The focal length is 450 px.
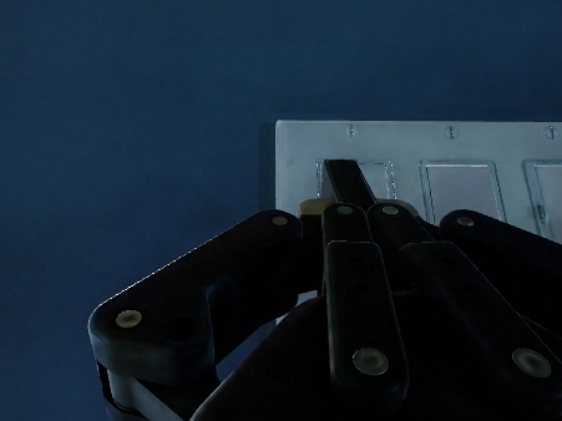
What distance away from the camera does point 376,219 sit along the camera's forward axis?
0.399 ft

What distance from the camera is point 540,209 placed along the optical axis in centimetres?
19.9

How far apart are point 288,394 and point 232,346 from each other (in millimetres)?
41

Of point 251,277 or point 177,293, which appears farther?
point 251,277

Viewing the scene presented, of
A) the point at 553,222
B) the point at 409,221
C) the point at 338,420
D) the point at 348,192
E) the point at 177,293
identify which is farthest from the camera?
the point at 553,222

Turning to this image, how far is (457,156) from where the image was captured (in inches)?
8.26

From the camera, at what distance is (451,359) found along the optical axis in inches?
3.26

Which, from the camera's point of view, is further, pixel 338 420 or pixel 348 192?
pixel 348 192

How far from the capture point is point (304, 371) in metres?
0.078

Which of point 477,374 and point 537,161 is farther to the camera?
point 537,161

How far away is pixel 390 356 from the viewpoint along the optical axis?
0.074 m

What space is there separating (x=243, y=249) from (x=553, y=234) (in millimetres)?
151

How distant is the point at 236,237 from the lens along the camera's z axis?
0.111 meters

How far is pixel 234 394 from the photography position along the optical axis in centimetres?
7.4

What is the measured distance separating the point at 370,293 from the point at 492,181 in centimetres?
14.2

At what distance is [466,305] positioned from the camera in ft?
0.281

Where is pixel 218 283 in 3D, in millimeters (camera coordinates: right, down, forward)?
(-14, 16, 99)

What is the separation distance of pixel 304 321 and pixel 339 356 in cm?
1.6

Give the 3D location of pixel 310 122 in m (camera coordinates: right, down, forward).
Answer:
(0.014, -0.041, 0.214)

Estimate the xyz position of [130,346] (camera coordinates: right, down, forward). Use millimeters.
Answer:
(-27, 24, 80)

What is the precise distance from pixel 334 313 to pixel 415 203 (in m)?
0.129

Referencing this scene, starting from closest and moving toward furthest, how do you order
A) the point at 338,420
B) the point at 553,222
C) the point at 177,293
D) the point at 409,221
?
the point at 338,420, the point at 177,293, the point at 409,221, the point at 553,222

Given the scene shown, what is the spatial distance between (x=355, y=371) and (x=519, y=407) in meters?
0.025
